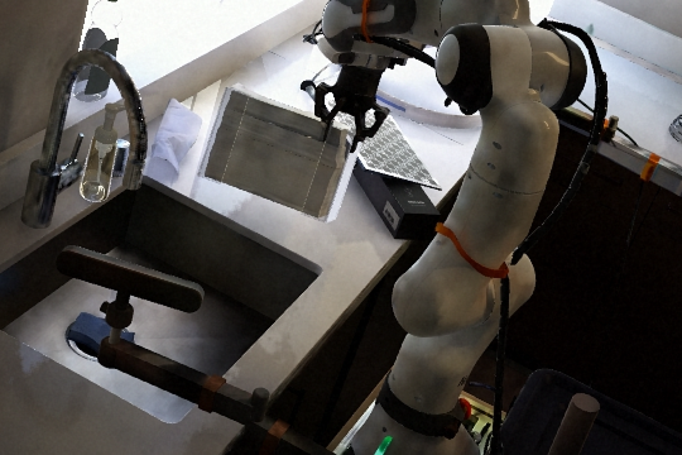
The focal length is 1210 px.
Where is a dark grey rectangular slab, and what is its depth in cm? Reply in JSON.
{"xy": [255, 127], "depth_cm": 224.3}
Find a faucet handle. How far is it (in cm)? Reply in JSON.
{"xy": [70, 164], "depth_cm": 213.7}
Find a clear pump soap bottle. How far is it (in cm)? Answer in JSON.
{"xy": [99, 159], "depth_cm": 218.3}
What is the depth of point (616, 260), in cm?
341.0
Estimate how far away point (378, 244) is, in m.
2.406
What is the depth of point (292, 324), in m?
2.102
